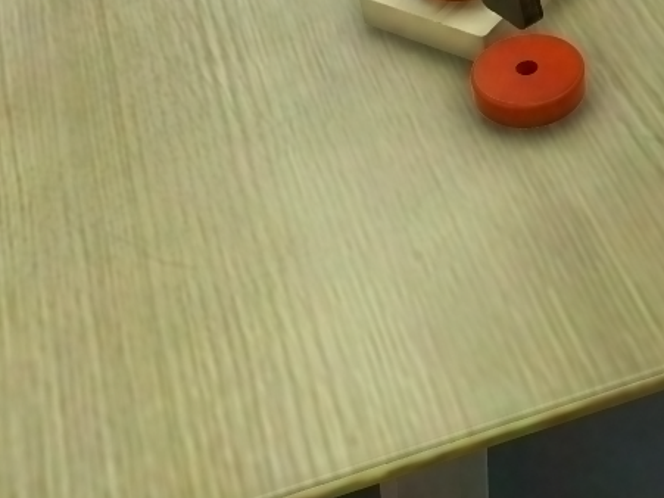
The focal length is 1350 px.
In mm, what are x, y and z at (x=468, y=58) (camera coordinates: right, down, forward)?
(45, -64, 448)

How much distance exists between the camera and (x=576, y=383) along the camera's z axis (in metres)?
0.350

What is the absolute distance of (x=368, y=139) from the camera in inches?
17.01

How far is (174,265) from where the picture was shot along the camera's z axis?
41.0 cm

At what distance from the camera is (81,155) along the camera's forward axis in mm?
454

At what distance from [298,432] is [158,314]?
0.064 m

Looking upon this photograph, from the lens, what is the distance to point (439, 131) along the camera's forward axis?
1.404ft

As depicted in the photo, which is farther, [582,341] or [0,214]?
[0,214]

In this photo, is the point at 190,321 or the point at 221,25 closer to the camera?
the point at 190,321

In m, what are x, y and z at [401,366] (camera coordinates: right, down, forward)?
(0.019, 0.032, 0.366)

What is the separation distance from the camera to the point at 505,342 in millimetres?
364

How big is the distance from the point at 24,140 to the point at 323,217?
11.6 cm

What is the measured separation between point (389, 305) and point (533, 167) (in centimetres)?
6.6

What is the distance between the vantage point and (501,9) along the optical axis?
38.2 cm

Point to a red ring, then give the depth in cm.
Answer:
(504, 96), 41.7 cm

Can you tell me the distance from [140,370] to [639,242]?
0.145m

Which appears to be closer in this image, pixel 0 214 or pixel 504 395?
pixel 504 395

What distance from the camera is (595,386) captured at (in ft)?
1.142
